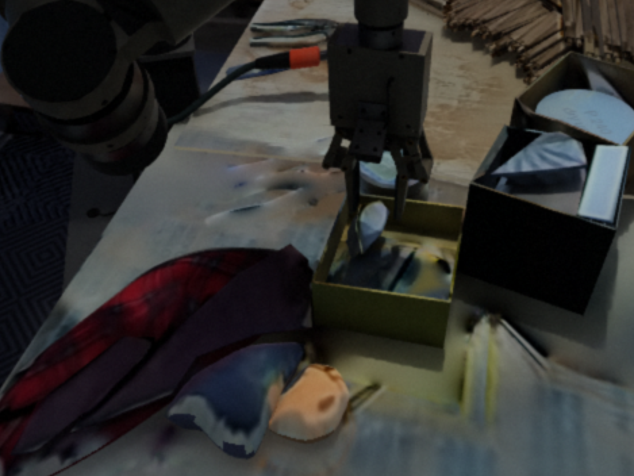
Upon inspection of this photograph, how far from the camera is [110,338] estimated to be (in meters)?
0.638

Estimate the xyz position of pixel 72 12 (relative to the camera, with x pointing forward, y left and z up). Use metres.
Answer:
(0.443, 0.161, 0.148)

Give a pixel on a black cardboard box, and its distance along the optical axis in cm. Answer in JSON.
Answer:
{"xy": [502, 223], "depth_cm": 64.0}

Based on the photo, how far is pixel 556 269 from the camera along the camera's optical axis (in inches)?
25.39

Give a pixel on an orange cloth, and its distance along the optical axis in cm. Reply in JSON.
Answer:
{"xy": [295, 407], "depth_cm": 58.1}

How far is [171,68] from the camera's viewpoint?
1176 millimetres

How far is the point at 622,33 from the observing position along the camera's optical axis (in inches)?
37.54

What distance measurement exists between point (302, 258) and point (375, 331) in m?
0.110

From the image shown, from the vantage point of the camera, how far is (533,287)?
67.6cm

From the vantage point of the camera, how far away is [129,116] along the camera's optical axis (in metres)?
0.482

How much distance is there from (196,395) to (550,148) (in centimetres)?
41.5

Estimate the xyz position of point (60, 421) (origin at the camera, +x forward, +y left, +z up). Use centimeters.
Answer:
(57.2, 21.8, -15.5)

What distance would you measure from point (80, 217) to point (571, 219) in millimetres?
1148

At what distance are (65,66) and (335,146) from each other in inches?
10.42

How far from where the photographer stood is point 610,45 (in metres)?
0.928

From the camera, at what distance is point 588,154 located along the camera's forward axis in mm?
687

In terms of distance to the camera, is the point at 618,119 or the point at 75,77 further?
the point at 618,119

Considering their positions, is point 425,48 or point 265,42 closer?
point 425,48

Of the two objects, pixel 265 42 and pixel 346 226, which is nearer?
pixel 346 226
